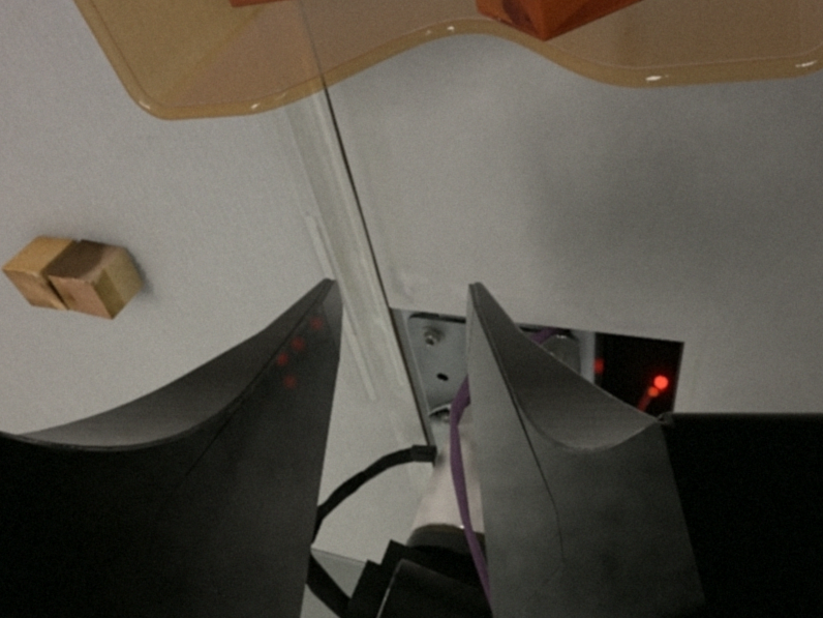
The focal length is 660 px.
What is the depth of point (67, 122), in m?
0.300
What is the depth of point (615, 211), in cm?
22.7
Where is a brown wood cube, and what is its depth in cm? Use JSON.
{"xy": [110, 277], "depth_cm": 34.9}
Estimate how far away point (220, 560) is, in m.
0.078
